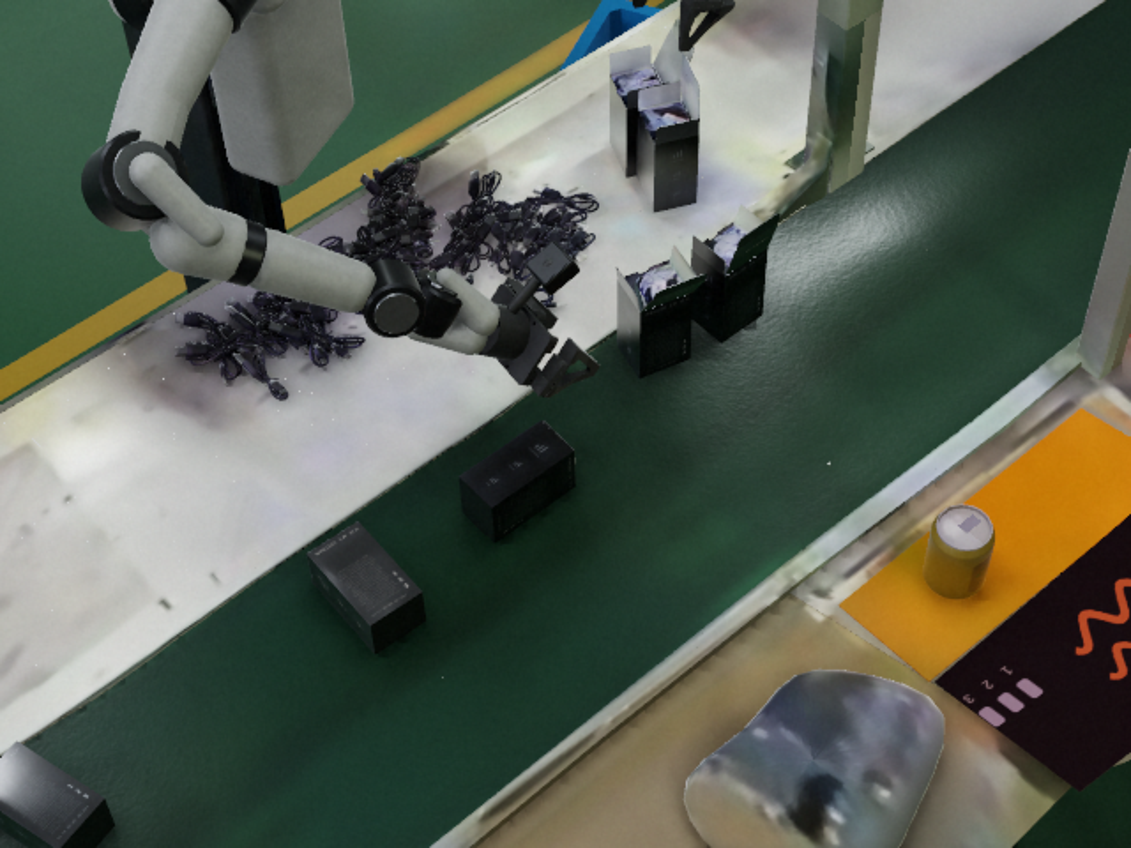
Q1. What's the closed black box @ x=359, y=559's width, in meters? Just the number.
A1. 0.08

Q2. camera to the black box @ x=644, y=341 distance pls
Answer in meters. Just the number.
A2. 2.38

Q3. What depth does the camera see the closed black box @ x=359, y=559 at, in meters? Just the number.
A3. 2.22

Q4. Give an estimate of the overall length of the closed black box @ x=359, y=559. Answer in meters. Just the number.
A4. 0.13

